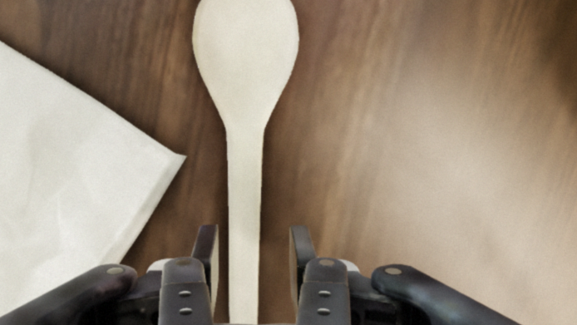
Question: Verify: the spot at pixel <288, 204> has smaller depth from the camera than the spot at pixel <209, 284>. (Y/N)
Answer: N

Question: the depth at the wooden spoon at <244, 80> (cm)? Number only.
Answer: 20.9

Question: Tell me the distance between the wooden spoon at <244, 80> and the spot at pixel <273, 66>. In cm, please. Number only.
Answer: 1.2

